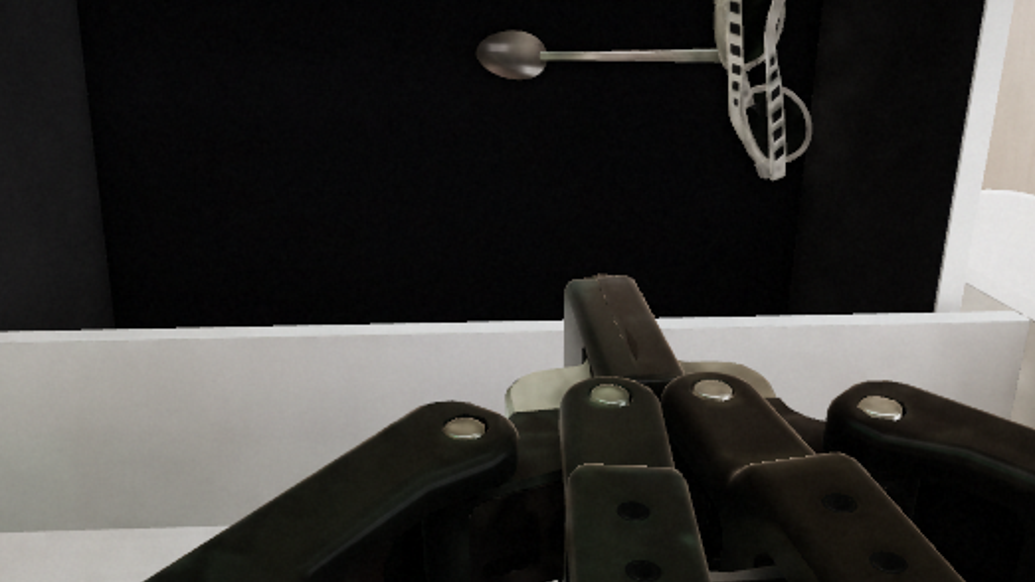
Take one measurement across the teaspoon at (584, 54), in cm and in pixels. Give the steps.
Real span ≈ 15.0 cm
Opposite edges: (477, 54), (718, 54)
Span in pixels = 718 - 477 = 241 px
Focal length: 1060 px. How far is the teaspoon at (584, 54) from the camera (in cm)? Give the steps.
Depth = focal length × real span / span in pixels = 1060 × 15.0 / 241 = 66.0 cm
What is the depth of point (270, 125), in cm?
67.1
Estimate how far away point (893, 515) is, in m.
0.097
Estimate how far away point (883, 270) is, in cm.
57.3
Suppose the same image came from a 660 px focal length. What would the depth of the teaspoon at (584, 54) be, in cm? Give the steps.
Depth = focal length × real span / span in pixels = 660 × 15.0 / 241 = 41.1 cm
